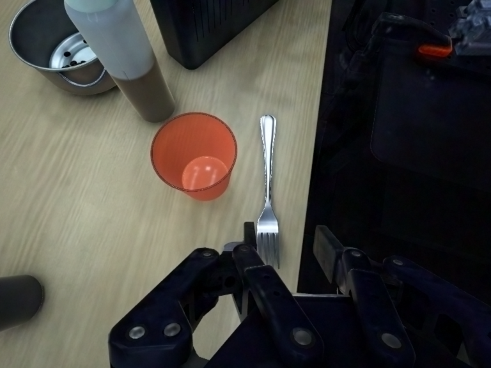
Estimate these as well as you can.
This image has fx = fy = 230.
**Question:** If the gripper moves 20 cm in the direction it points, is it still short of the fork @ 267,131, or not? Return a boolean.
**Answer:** False

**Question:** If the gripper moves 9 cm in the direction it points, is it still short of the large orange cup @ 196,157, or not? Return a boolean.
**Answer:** True

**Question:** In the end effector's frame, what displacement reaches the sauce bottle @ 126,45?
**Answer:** 12.3 cm to the left / 13.9 cm up / 5.7 cm forward

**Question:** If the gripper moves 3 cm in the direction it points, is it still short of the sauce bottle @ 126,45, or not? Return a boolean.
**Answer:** True

